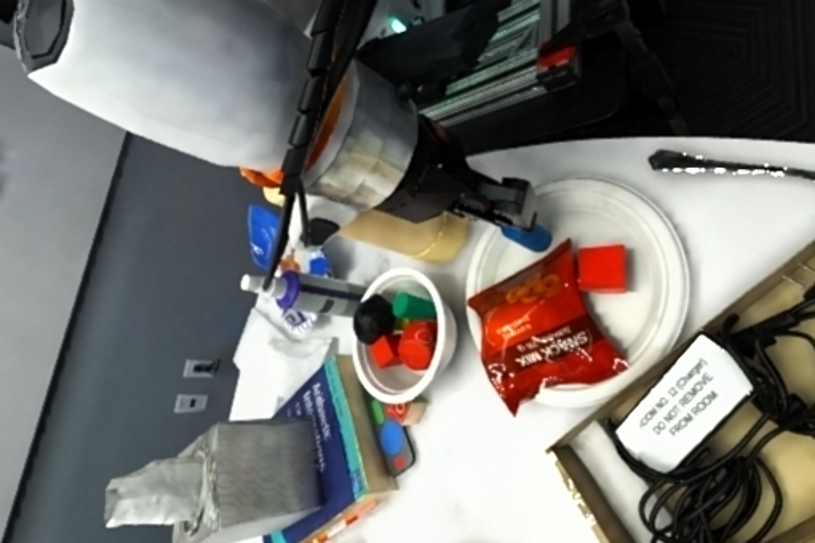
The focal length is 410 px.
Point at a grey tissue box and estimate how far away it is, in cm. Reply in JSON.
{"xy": [278, 460], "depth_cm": 50.7}
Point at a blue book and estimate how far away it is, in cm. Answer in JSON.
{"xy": [331, 395], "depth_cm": 55.9}
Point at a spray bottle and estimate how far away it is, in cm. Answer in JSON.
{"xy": [314, 301], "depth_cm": 52.6}
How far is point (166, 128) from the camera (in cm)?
18.5
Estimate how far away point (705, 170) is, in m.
0.347
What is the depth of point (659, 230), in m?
0.357
